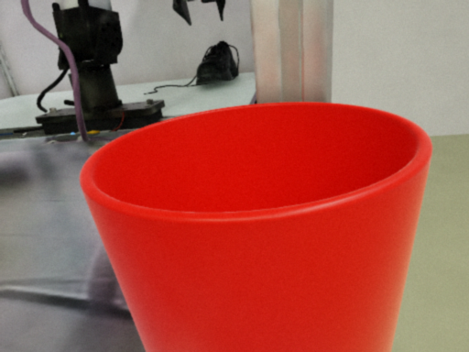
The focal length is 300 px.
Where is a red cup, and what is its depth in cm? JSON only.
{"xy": [247, 186], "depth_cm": 12.5}
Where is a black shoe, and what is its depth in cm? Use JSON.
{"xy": [218, 59], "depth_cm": 85.8}
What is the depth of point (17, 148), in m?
0.388
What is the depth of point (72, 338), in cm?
10.9
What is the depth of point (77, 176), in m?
0.266
